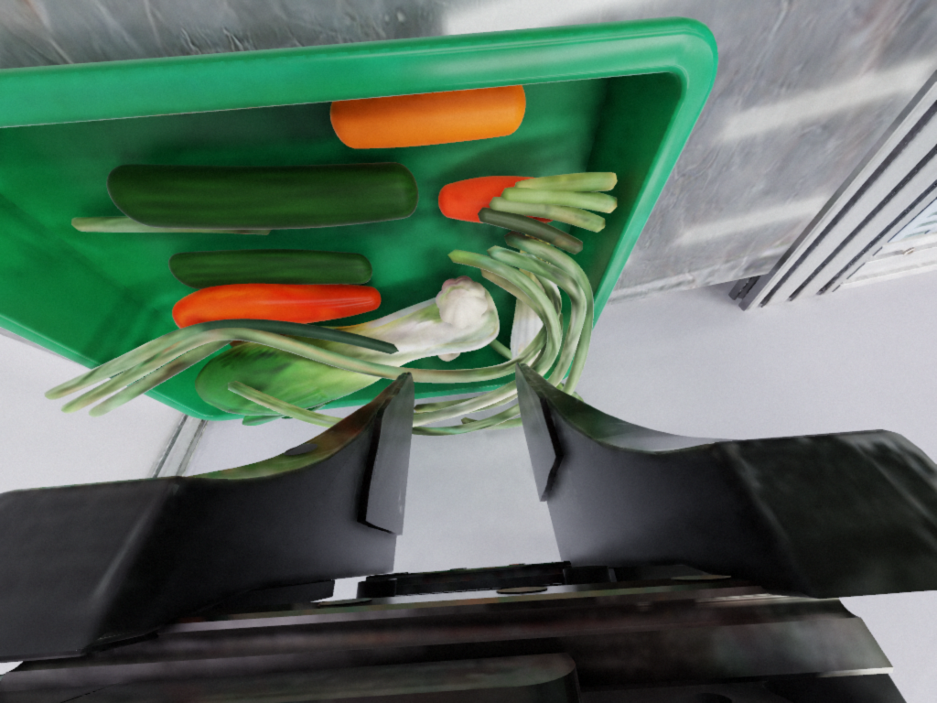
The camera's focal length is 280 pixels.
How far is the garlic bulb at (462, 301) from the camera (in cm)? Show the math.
Real size ~ 3.3 cm
Edge pixels: (439, 308), (484, 295)
Apparent size = sqrt((484 - 439)**2 + (308 - 295)**2) = 47 px
Distance from the camera = focal length * real size / apparent size = 280 * 3.3 / 47 = 19.7 cm
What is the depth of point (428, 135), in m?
0.13
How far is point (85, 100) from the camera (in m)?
0.09
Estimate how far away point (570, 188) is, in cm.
14.1
